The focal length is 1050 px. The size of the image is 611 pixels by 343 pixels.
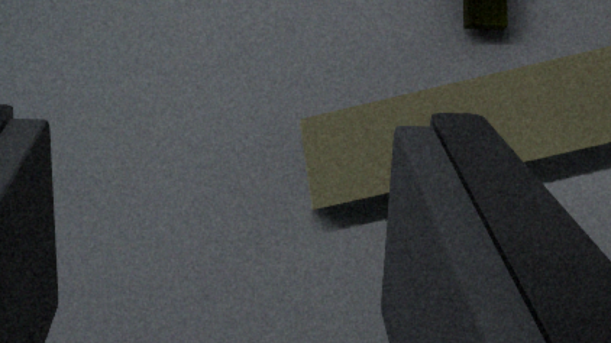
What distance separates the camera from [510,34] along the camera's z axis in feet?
0.80

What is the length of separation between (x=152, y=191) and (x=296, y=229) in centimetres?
3.4

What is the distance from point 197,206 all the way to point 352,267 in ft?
0.12

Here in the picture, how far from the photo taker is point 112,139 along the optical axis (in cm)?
24.0

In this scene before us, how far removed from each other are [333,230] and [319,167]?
0.02m

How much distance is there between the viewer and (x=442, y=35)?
244mm

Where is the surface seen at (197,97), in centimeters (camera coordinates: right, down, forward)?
(-2.5, -1.7, 24.1)

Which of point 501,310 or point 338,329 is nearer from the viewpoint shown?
point 501,310

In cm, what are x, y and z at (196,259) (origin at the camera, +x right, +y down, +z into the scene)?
(-2.5, 2.0, 23.9)

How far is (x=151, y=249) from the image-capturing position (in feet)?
0.78

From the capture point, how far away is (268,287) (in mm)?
239

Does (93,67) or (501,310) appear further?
(93,67)

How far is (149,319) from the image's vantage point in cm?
23.8

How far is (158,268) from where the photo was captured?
0.24 m

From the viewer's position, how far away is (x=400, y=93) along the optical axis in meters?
0.24

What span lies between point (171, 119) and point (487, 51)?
2.91 inches

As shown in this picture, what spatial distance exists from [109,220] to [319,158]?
0.05 metres

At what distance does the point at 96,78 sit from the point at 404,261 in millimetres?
172

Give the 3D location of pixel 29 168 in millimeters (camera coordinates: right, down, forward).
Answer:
(-21, 0, 78)

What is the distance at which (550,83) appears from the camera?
0.23 metres

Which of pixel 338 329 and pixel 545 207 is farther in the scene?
pixel 338 329
